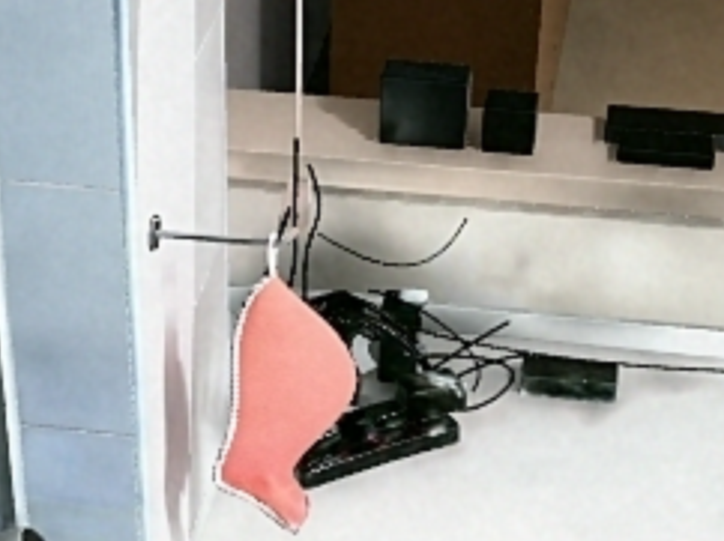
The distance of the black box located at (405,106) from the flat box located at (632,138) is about 1 ft.
